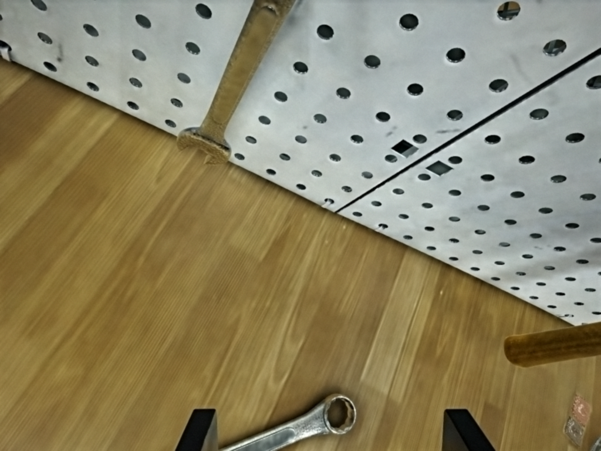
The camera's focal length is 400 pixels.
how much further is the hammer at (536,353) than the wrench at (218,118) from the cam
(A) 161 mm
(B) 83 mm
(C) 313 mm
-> (B)
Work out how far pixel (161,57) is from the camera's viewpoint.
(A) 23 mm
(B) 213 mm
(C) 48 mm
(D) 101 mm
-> (B)
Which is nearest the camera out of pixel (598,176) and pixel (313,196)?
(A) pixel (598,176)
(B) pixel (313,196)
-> (A)
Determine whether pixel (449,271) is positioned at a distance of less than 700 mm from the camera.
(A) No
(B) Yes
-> (B)
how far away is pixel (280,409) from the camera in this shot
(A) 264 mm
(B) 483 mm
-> (A)
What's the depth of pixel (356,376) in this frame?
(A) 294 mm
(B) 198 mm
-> (A)
